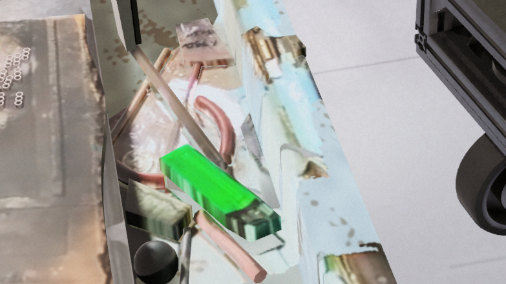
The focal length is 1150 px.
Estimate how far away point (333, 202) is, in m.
0.582
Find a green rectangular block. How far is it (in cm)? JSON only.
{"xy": [200, 177], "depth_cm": 64.7}
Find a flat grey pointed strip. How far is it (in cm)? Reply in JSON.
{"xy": [258, 168], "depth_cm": 67.5}
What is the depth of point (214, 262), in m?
0.622
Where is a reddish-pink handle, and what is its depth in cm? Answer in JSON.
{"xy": [212, 226], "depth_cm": 63.1}
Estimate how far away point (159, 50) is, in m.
0.782
